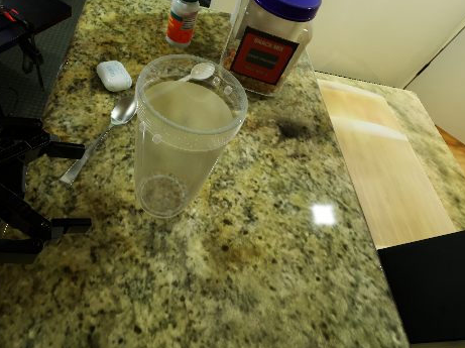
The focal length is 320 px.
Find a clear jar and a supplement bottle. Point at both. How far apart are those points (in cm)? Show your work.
Clear jar: at (251, 54), depth ≈ 53.6 cm
Supplement bottle: at (179, 22), depth ≈ 58.3 cm
Gap across the image ≈ 14.6 cm
Depth gap = 58.3 − 53.6 = 4.7 cm
Straight-line distance = √(gap across the image² + depth gap²) = √(14.6² + 4.7²) = 15.3 cm
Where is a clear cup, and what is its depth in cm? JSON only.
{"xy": [166, 141], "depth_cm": 26.1}
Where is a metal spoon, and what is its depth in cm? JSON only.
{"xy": [125, 112], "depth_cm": 48.9}
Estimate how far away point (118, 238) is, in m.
0.377
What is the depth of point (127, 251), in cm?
37.0
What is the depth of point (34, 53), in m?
0.901
